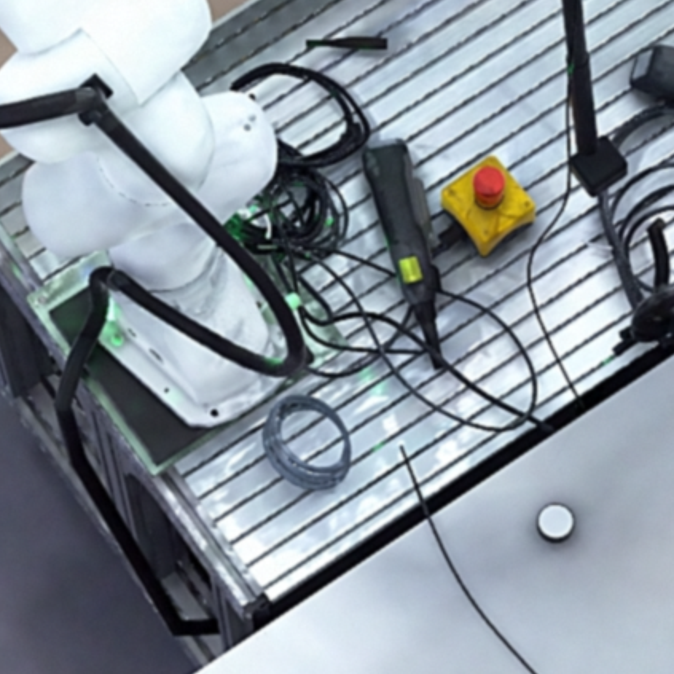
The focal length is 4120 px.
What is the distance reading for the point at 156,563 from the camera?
4885 millimetres

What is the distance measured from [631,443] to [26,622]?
113.2cm

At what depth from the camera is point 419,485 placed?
4325 millimetres

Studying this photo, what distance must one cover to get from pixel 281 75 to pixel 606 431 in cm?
58.0

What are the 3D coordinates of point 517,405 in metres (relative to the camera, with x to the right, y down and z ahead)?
(0.190, 0.072, 4.348)

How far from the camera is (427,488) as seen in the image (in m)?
4.32

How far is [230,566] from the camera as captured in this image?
430.9 cm

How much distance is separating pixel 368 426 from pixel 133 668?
0.82 metres

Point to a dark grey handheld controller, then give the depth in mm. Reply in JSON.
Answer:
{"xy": [416, 271], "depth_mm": 4364}

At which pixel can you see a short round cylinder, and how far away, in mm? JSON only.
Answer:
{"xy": [556, 526], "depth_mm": 4152}

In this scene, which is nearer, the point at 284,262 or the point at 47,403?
the point at 284,262

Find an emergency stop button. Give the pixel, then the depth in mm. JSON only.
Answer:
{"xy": [491, 217], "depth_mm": 4364}

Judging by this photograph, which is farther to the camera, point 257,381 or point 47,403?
point 47,403

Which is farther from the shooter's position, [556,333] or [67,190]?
[556,333]

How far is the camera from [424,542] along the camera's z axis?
13.671ft

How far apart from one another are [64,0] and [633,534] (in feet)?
2.91

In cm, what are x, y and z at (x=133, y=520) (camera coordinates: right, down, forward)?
(-23.1, 20.8, 467.5)

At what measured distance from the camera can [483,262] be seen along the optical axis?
4.41 metres

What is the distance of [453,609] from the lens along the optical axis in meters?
4.14

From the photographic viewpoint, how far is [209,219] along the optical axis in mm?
3799
